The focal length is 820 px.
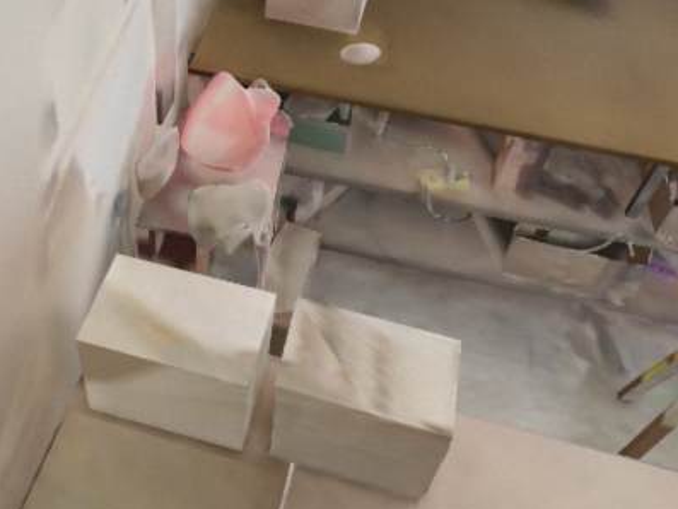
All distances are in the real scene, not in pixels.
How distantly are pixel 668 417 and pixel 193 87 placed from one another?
1.684 m

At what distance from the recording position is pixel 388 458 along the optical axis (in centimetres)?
156.4

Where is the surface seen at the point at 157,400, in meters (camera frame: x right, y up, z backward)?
(-0.355, -0.287, -1.578)

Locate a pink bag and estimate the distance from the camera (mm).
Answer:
[224, 132], 2089 mm

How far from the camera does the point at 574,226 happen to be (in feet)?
8.626

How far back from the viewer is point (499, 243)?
9.775ft

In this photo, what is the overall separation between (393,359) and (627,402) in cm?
157.9

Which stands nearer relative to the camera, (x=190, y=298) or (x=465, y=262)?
(x=190, y=298)

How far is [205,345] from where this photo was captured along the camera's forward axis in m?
1.497

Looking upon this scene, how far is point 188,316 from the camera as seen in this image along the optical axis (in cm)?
152.9

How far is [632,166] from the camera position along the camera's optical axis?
9.247 ft

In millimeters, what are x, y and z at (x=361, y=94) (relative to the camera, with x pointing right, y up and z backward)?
(60, 461, -2373)

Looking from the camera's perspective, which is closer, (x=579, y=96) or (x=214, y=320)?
(x=214, y=320)

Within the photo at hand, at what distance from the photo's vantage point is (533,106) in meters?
2.422

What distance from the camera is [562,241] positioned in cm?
302.2

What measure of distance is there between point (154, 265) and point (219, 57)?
3.364 feet

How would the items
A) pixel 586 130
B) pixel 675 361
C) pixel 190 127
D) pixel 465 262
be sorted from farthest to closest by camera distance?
pixel 465 262
pixel 675 361
pixel 586 130
pixel 190 127

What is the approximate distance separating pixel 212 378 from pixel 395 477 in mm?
411
